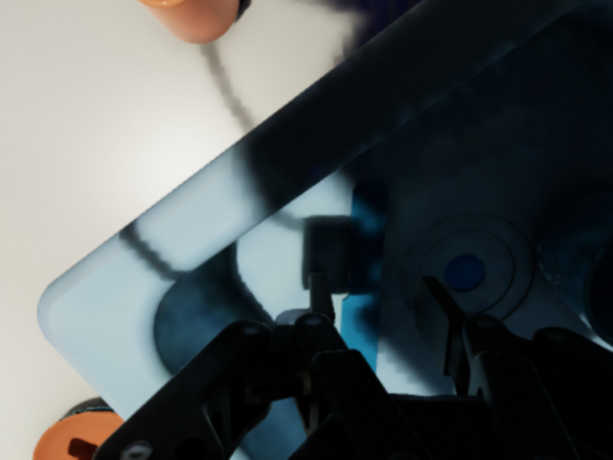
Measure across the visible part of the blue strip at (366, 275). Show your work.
Real size ≈ 1.4 cm
Opposite edges: (349, 274), (381, 277)
Size in the image = √((381 − 349)² + (277 − 274)²) = 32 px
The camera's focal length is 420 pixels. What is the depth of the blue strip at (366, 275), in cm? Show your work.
Distance from the camera = focal length × real size / size in the image = 420 × 1.4 / 32 = 18.4 cm
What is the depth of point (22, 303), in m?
0.243
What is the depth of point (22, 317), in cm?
24.5
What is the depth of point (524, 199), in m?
0.178
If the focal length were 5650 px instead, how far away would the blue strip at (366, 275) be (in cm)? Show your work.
Distance from the camera = focal length × real size / size in the image = 5650 × 1.4 / 32 = 247.2 cm
